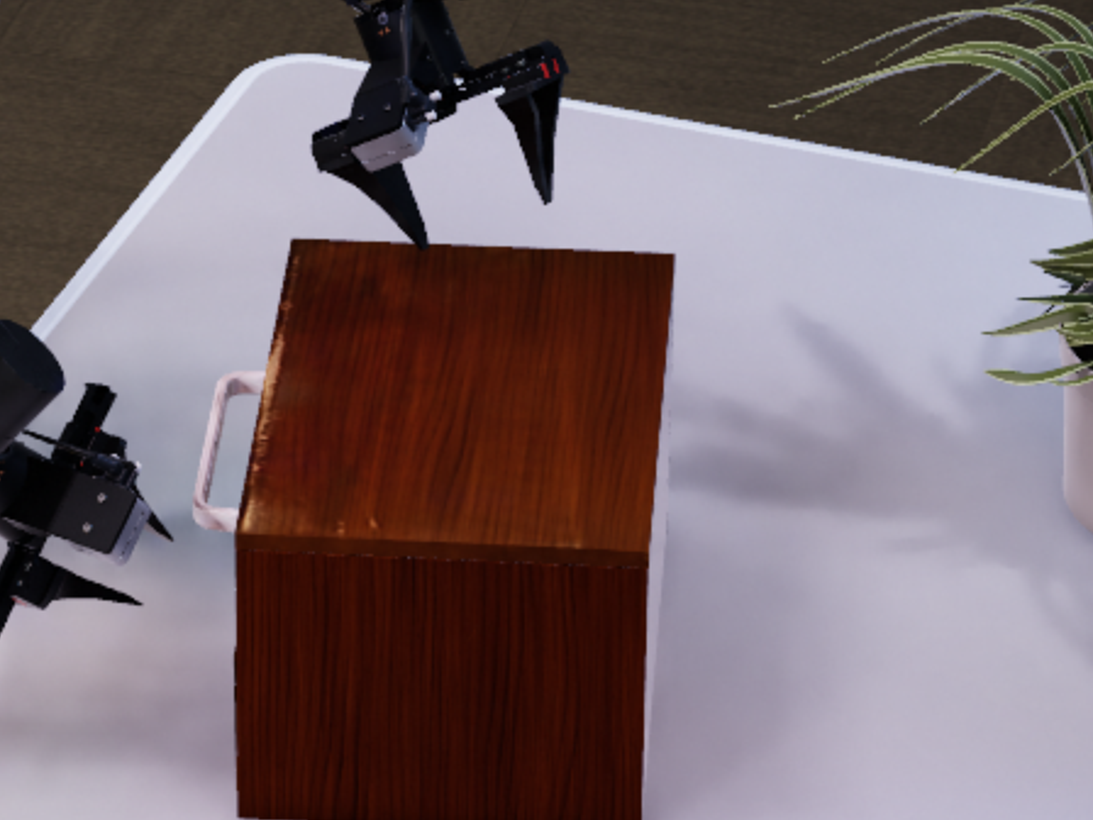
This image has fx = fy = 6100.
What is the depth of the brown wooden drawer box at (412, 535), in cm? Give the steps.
Physical size ~ 28.6 cm
Opposite edges: (205, 527), (665, 546)
Size in the image = sqrt((665 - 205)**2 + (546 - 527)**2) = 460 px
Depth = focal length * physical size / size in the image = 6100 * 28.6 / 460 = 379.3 cm
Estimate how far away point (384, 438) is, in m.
3.765
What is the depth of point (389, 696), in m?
3.727
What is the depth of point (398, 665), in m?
3.714
